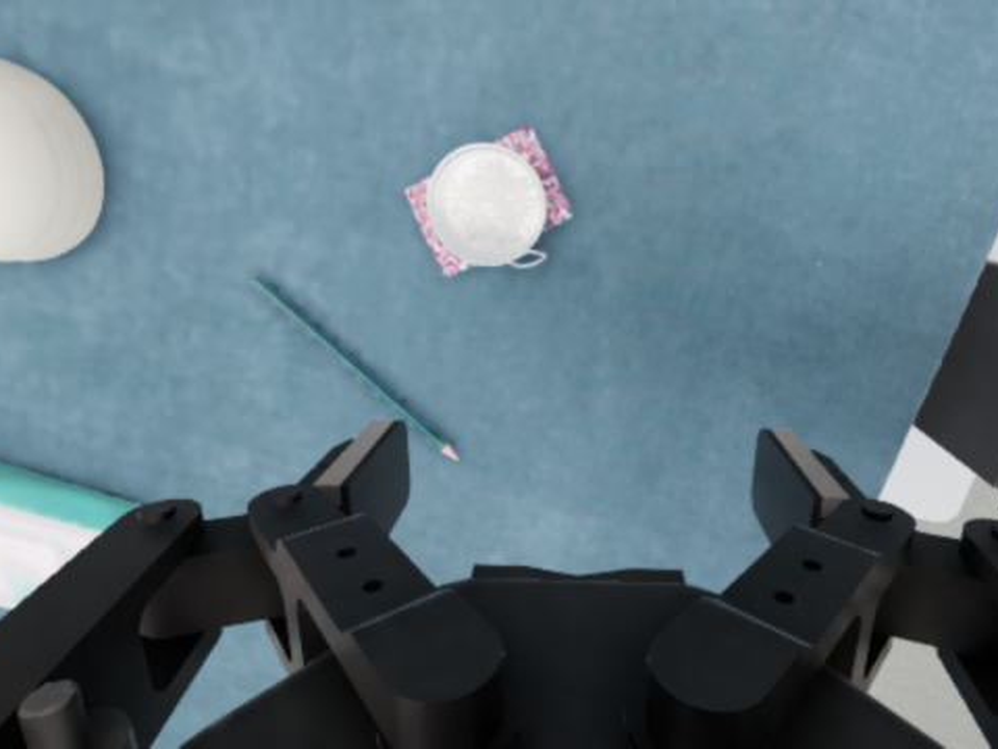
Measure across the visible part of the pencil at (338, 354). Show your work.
Physical size: about 17.0 cm
Opposite edges: (253, 279), (460, 461)
Apparent size = sqrt((460 - 253)^2 + (461 - 279)^2) = 276 px
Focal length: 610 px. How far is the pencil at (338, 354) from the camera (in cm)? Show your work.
Distance = focal length * physical size / apparent size = 610 * 17.0 / 276 = 37.6 cm
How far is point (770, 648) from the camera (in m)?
0.062
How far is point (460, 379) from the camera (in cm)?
39.5
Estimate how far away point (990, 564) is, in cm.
9.1
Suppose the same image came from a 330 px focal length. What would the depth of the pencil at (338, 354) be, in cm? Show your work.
Distance = focal length * physical size / apparent size = 330 * 17.0 / 276 = 20.3 cm
